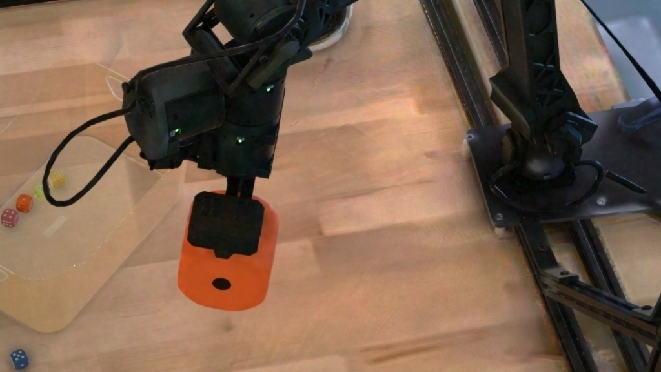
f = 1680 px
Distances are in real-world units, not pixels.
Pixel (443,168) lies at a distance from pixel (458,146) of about 0.04 m.
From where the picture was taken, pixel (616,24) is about 3.13 m away.
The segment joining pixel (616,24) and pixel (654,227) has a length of 1.45 m.
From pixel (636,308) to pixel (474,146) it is 0.36 m.
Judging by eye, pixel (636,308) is 1.44 m from the camera.
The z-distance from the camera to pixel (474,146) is 1.75 m.
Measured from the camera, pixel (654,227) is 1.73 m away.
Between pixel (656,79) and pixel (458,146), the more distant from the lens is pixel (656,79).
